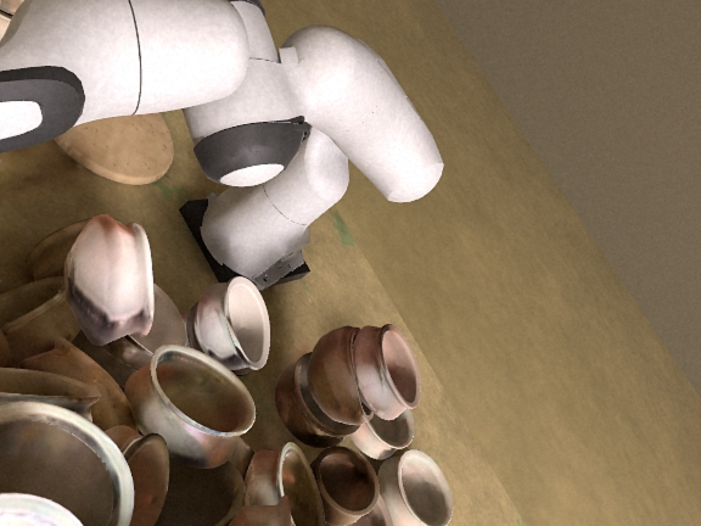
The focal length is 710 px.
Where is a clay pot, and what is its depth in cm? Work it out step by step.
Location: (122, 268)
Edge pixels: (103, 214), (113, 340)
Size in pixels = sqrt((113 - 103)^2 + (340 - 214)^2) = 126 px
Actual size: about 13.2 cm
Distance = focal length * actual size / size in pixels = 710 * 13.2 / 126 = 74.4 cm
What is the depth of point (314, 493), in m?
0.880
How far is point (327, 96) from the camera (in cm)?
74.2
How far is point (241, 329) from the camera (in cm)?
102.4
